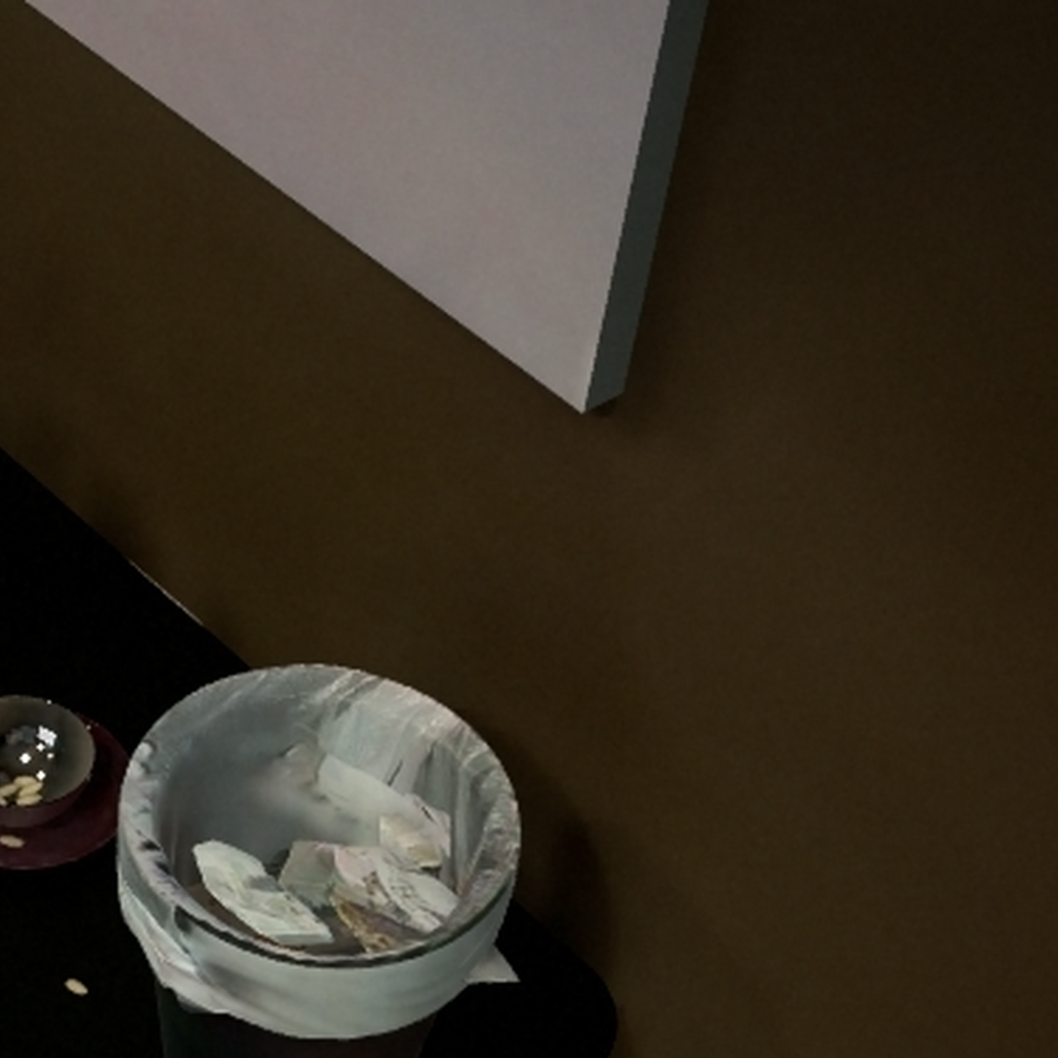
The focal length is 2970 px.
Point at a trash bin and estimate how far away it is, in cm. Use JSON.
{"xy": [285, 749], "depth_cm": 217.1}
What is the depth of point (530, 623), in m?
2.223
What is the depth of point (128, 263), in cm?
245.0
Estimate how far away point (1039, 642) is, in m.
1.826
